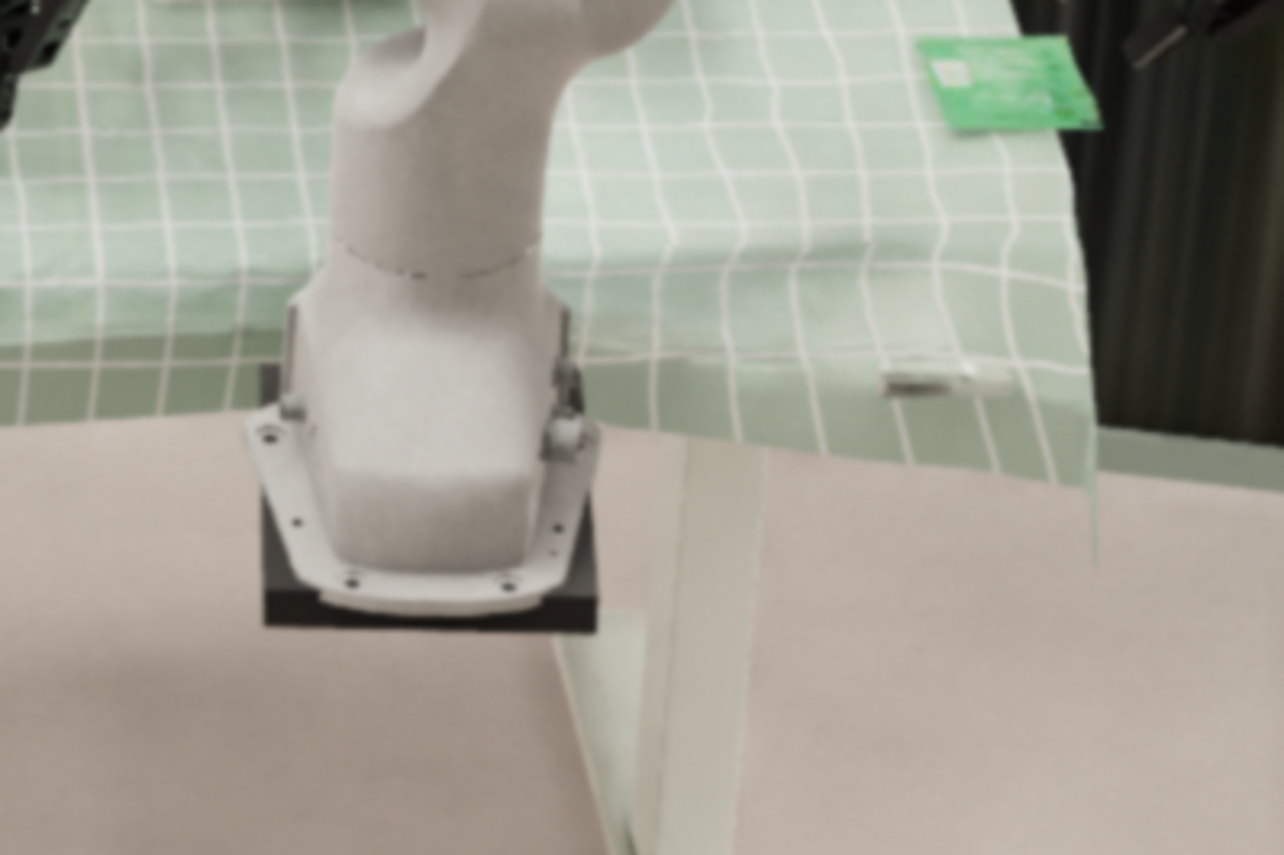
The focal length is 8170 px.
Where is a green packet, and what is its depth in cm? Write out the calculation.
Pixel: (1008, 69)
Edges: (929, 82), (1083, 82)
Size in the image = 1083 - 929 = 154 px
Physical size: about 8.9 cm
Depth = focal length * physical size / size in the image = 8170 * 8.9 / 154 = 472.2 cm
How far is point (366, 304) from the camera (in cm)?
416.9
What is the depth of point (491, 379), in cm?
416.1
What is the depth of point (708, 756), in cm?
505.1
